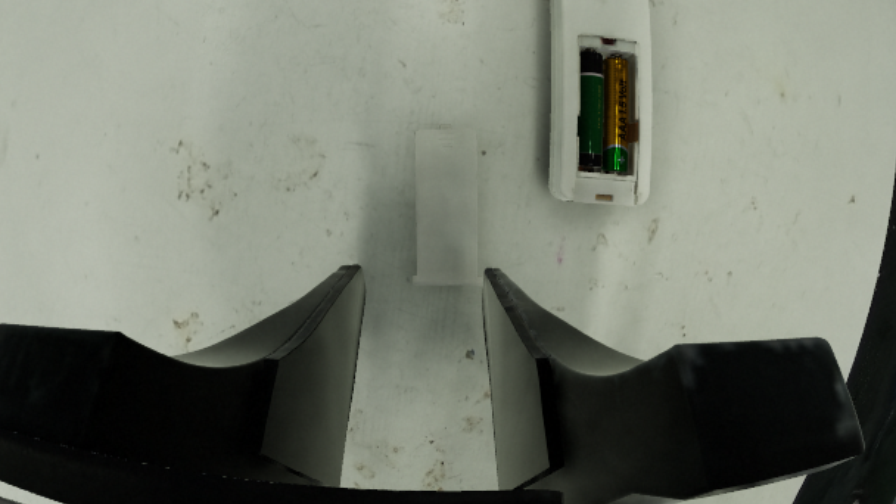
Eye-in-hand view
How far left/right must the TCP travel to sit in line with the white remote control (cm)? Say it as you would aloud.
Seven centimetres to the right.
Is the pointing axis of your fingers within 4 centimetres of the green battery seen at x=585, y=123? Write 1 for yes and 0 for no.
0
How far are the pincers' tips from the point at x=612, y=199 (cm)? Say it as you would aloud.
Eight centimetres.
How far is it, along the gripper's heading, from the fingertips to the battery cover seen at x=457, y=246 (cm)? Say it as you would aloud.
Three centimetres.
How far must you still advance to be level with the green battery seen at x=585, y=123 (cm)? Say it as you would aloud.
Five centimetres.
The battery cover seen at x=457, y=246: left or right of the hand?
Right.
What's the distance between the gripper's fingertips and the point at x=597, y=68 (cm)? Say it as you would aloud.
Ten centimetres.
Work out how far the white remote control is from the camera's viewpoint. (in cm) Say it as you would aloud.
Fifteen centimetres.
